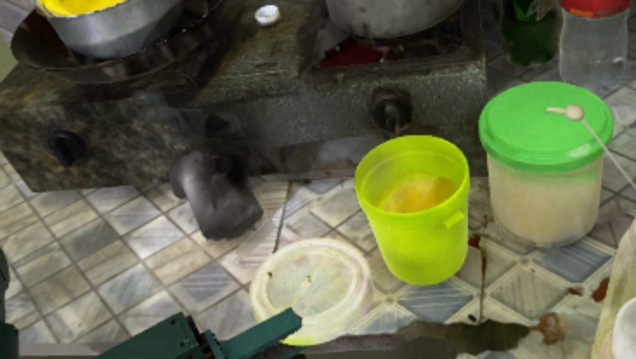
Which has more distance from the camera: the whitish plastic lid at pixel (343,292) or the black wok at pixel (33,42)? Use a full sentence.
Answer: Out of the black wok at pixel (33,42) and the whitish plastic lid at pixel (343,292), the one further from the camera is the black wok.
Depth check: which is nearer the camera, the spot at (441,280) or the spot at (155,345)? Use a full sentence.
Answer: Of the spot at (155,345) and the spot at (441,280), the one nearer the lens is the spot at (155,345).
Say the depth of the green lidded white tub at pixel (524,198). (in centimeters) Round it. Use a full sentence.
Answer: From the lens, the green lidded white tub at pixel (524,198) is about 65 centimetres away.
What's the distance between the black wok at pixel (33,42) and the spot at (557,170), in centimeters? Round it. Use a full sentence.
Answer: The actual distance between the black wok at pixel (33,42) and the spot at (557,170) is close to 71 centimetres.
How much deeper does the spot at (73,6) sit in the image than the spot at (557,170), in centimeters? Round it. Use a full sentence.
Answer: Taking the spot at (557,170) as the reference, the spot at (73,6) is farther away by 24 centimetres.
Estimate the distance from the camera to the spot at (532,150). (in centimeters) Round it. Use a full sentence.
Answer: The spot at (532,150) has a depth from the camera of 61 centimetres.
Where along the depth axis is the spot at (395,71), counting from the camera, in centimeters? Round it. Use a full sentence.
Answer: Looking through the camera, the spot at (395,71) is about 71 centimetres away.
